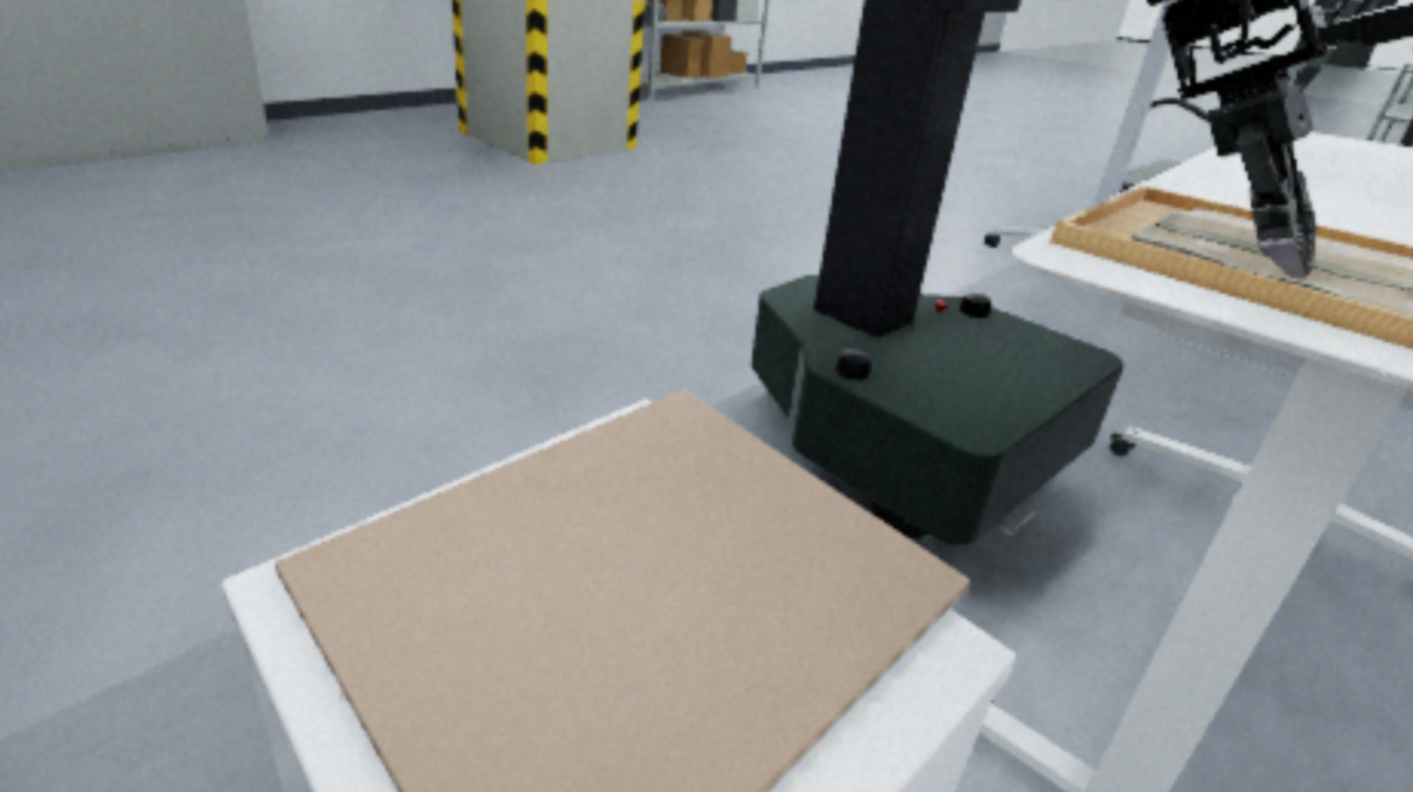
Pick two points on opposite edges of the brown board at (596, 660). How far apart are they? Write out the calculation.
Real span ≈ 56.7 cm
Edges: (388, 776), (867, 510)
Span in pixels = √((867 − 388)² + (776 − 510)²) = 548 px
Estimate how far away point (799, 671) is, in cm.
68.5
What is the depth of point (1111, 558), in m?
1.497
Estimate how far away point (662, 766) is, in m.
0.599
